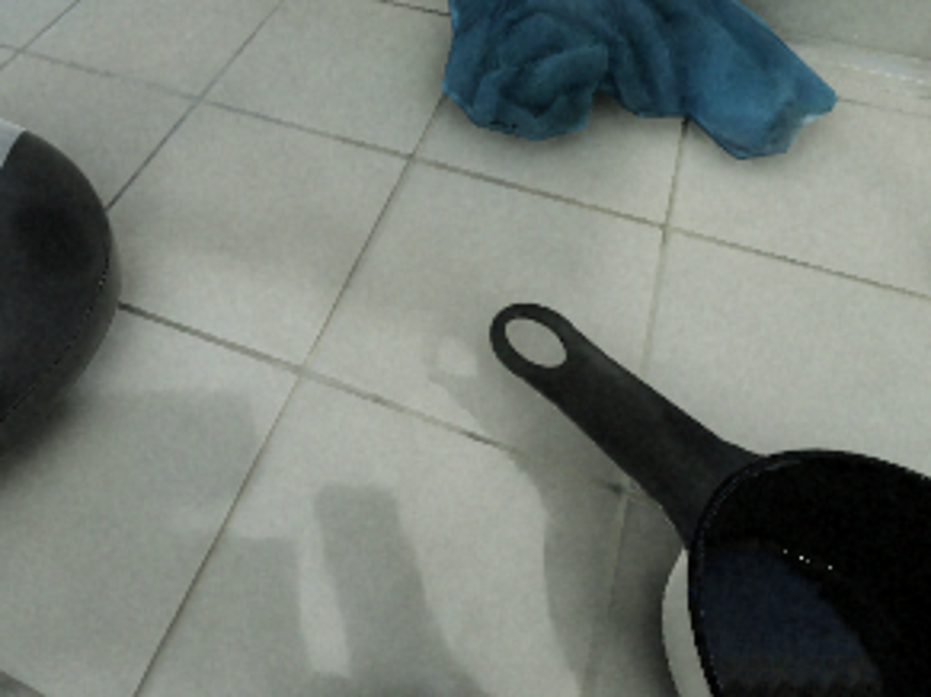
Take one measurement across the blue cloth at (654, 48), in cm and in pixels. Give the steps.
True size ≈ 17.0 cm
Edges: (451, 14), (821, 77)
Size in the image = √((821 - 451)² + (77 - 14)²) = 375 px
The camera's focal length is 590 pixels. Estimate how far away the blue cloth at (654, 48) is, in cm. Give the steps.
Depth = focal length × true size / size in the image = 590 × 17.0 / 375 = 26.7 cm
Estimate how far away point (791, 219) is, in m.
0.25
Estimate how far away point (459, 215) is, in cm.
25.0
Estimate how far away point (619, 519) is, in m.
0.18
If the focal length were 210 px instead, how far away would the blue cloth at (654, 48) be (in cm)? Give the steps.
Depth = focal length × true size / size in the image = 210 × 17.0 / 375 = 9.5 cm
